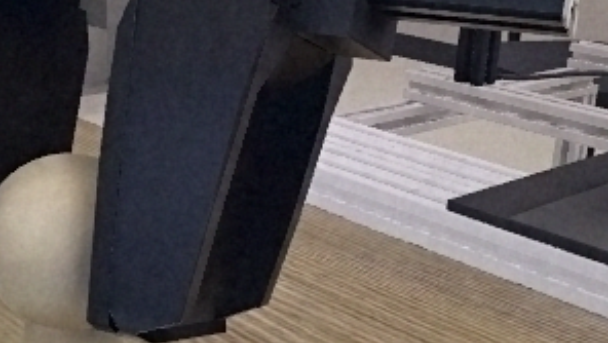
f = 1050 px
Operator: Hey, which is nearer the camera, point <553, 243> or point <17, 198>?
Robot: point <17, 198>
Operator: Hey, which is nearer the camera, point <116, 235> or point <52, 44>?
Robot: point <116, 235>
Operator: Distance from camera to point <120, 214>: does it exceed 0.2 m?
Robot: Nope
